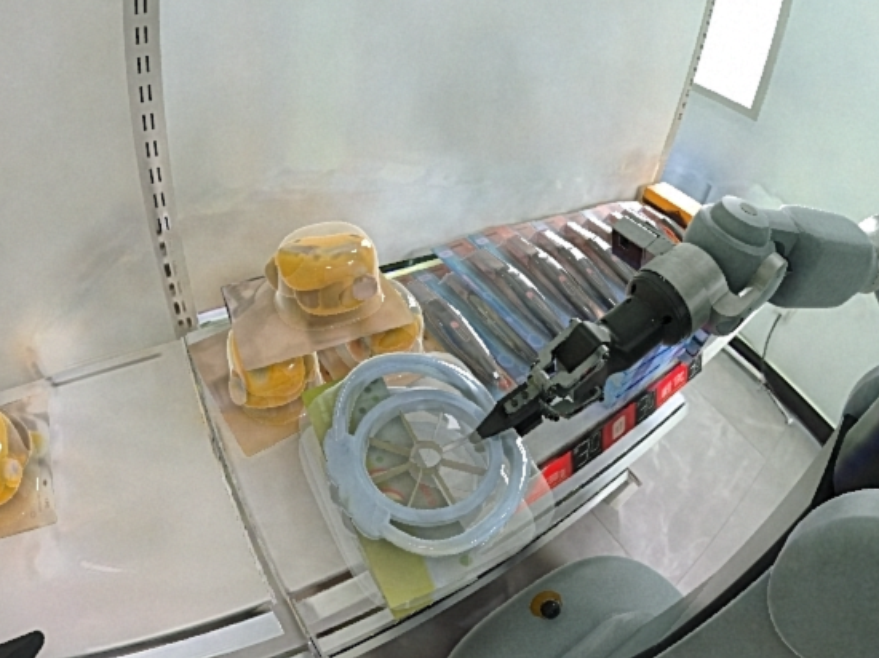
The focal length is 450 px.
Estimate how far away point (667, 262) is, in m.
0.330
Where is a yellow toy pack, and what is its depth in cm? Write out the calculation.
Position in the image: (328, 270)
Edge pixels: (295, 230), (330, 346)
Span in the image = √((330 - 295)² + (346 - 230)²) = 121 px
Real span ≈ 10.7 cm
Distance from the camera = focal length · real span / span in the image = 450 · 10.7 / 121 = 39.8 cm
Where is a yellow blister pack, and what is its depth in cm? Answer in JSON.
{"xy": [5, 455], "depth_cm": 26.4}
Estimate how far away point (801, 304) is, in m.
0.353
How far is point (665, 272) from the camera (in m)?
0.324
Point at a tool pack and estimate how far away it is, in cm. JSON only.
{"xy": [531, 326], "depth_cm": 48.8}
